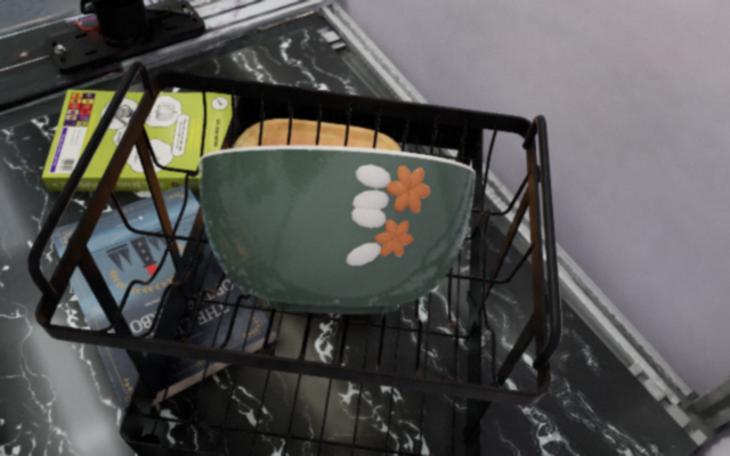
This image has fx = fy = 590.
<question>What's the depth of the black wire dish rack seen at (398,114) in this frame (centimeters)? Digits only.</question>
<answer>42.4</answer>
<question>Estimate the camera's range to the spot at (684,434). Measure in centimeters. Digits only.</question>
<answer>54.7</answer>
<question>What's the depth of the spot at (692,27) in this frame (centimeters)? Digits only.</question>
<answer>46.3</answer>
<question>Depth check: is the spot at (538,300) in front of the spot at (454,192) from the camera's point of view?</question>
<answer>no</answer>
<question>Tell me the distance from the viewpoint to the spot at (315,161). Measure in centimeters. Digits only.</question>
<answer>26.0</answer>
